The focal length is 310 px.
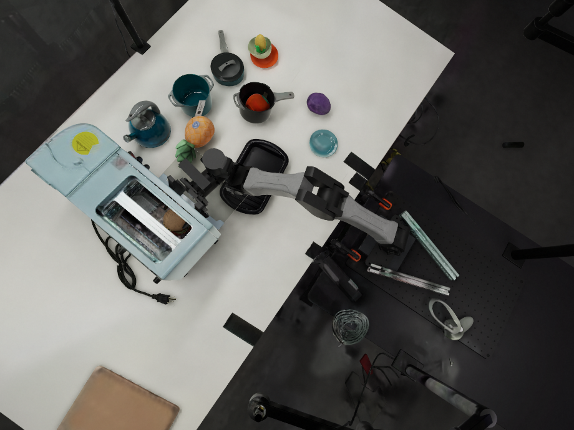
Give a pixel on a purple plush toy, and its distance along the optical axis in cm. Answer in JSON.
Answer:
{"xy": [320, 103], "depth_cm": 105.2}

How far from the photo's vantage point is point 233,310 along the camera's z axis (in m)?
0.95

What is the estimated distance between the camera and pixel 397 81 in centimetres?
116.4

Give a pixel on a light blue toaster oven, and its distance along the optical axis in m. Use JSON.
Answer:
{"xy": [104, 186], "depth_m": 0.794}

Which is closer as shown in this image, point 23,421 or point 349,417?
point 23,421

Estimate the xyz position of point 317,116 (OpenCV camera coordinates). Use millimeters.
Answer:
(110, -351, 1107)

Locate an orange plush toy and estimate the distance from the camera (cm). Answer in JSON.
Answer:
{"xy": [198, 132], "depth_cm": 97.9}

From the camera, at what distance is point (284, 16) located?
1.18 m

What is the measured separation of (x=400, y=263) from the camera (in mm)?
986

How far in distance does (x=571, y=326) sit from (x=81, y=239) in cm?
162.8

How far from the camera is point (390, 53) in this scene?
1186 millimetres

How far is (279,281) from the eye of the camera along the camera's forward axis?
98.1cm

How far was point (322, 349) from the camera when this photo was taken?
5.496 feet

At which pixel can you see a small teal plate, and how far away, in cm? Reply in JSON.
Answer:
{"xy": [321, 148], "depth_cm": 108.2}

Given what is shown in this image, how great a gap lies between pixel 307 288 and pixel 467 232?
864 mm

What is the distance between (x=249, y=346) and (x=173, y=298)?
0.27 m

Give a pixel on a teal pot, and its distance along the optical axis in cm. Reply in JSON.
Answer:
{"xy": [193, 93], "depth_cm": 108.4}

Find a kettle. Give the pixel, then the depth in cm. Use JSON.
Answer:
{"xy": [148, 141], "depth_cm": 99.9}

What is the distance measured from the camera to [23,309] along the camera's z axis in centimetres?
91.1

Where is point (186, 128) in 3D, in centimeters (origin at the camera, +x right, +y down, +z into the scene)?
(-31.3, -27.3, 99.0)

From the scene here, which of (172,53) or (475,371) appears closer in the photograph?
(475,371)

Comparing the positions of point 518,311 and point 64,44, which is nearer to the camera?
point 518,311

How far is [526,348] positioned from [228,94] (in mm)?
1327
